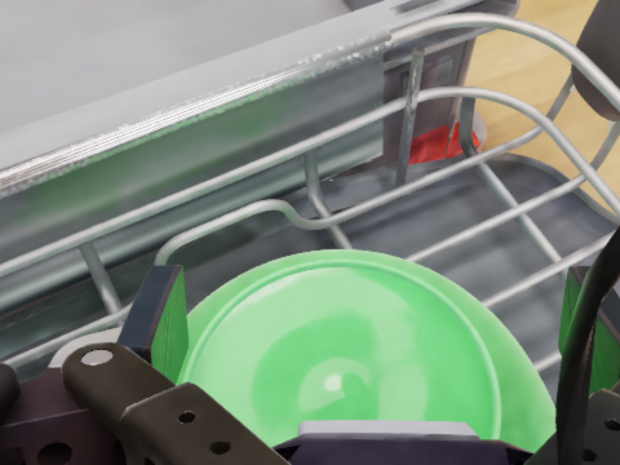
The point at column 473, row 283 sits 33.9 centimeters from the camera.
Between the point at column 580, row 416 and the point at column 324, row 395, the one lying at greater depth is the point at column 324, row 395.
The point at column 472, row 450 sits 11.5 centimeters from the camera.
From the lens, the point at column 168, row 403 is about 11.8 centimeters away.
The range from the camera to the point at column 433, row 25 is 28.9 centimeters.
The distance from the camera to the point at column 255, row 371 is 21.9 centimeters.
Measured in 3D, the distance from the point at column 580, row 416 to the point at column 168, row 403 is 5.9 centimeters.
